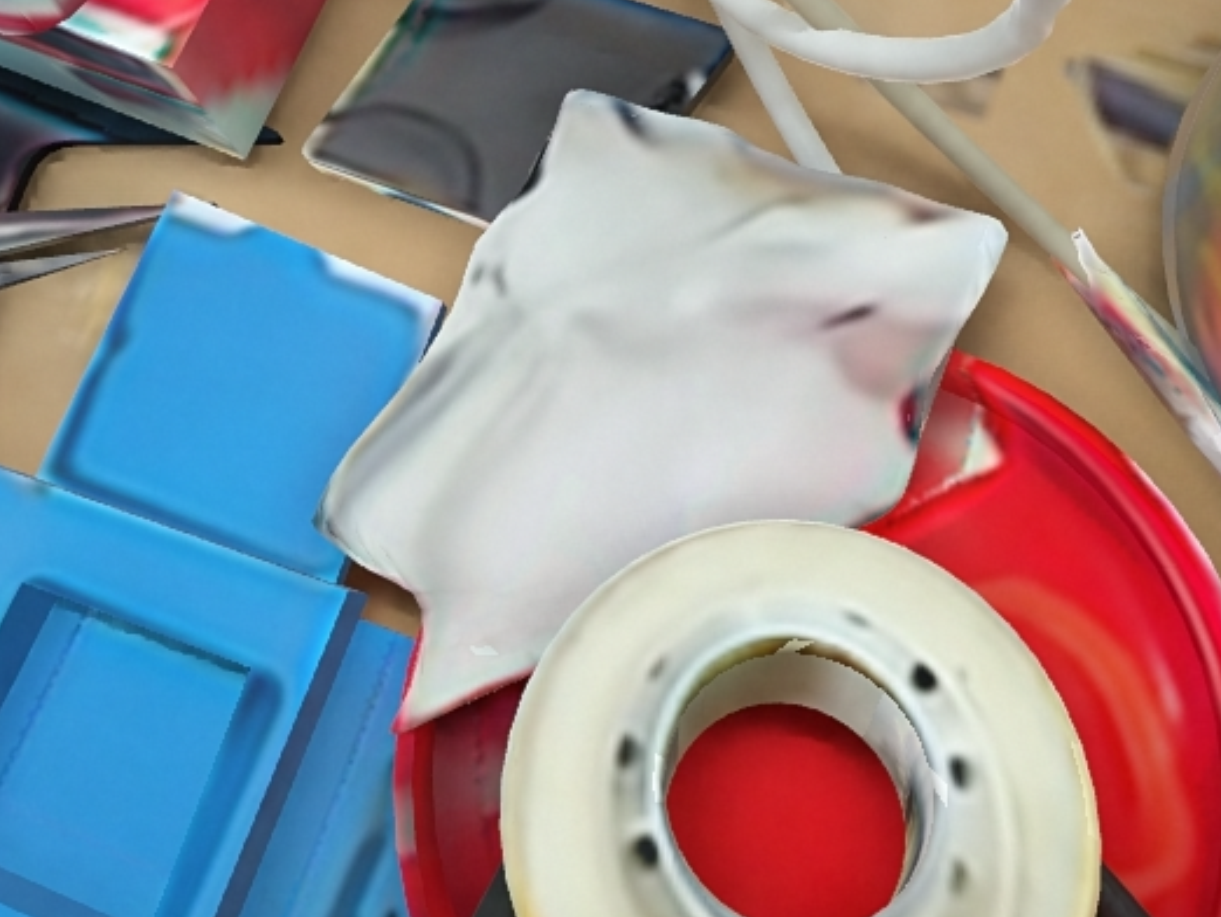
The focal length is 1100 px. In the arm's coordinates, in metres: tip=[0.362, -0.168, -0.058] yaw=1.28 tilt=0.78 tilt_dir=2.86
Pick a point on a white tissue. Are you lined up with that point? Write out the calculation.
White tissue: pixel (637, 281)
Where the gripper would land if lowered straight down: (773, 860)
Offset right in the image ≈ -0.015 m
Offset up in the image ≈ 0.065 m
Image right, in the arm's axes = (cos(yaw), sin(yaw)) = (cos(1.28), sin(1.28)) = (0.287, 0.958)
Image up, in the arm's axes = (-sin(yaw), cos(yaw)) = (-0.958, 0.287)
Move = offset right * image right + offset up * image up = -0.015 * (0.287, 0.958) + 0.065 * (-0.958, 0.287) = (-0.067, 0.004) m
Target = tip + move = (0.362, -0.168) + (-0.067, 0.004) = (0.295, -0.164) m
Length of the move = sqrt((-0.067)^2 + 0.004^2) = 0.067 m
Lined up (within 0.02 m)? 0.067 >= 0.02, so no
